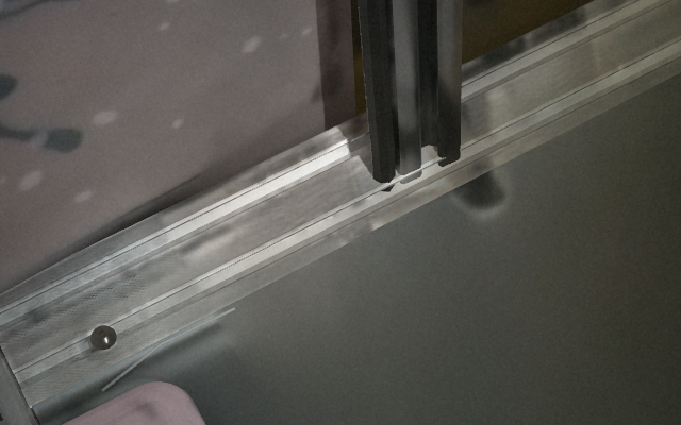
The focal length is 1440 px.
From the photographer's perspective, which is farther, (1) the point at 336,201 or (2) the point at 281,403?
(1) the point at 336,201

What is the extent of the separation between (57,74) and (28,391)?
0.477 ft

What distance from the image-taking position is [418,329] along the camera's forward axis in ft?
1.973

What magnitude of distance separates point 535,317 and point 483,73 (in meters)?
0.130

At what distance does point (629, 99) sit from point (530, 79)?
46 millimetres

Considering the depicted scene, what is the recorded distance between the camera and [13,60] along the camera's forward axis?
0.508 metres

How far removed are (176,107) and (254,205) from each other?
0.069m

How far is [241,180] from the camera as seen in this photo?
648mm

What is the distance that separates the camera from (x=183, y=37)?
558 mm

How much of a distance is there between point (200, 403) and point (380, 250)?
10.3 centimetres

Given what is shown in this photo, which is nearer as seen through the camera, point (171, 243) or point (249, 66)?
point (249, 66)

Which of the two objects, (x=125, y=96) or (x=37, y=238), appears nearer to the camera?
(x=125, y=96)

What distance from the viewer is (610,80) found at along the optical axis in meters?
0.674

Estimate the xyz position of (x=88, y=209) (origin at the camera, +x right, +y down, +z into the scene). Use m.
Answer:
(-0.107, -0.001, 0.613)

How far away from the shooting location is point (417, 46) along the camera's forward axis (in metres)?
0.573

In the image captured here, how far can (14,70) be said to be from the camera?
0.513m

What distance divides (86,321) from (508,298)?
180 millimetres

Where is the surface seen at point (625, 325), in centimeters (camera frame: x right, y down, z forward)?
(11.8, 4.7, 59.7)

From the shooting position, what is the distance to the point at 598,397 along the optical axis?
1.904 feet

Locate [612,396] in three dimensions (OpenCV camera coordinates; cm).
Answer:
(11.0, 7.5, 58.0)

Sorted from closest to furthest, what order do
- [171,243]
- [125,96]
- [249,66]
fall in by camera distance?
[125,96] → [249,66] → [171,243]

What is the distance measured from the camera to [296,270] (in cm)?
62.0

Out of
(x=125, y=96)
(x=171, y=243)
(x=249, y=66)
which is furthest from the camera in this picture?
(x=171, y=243)
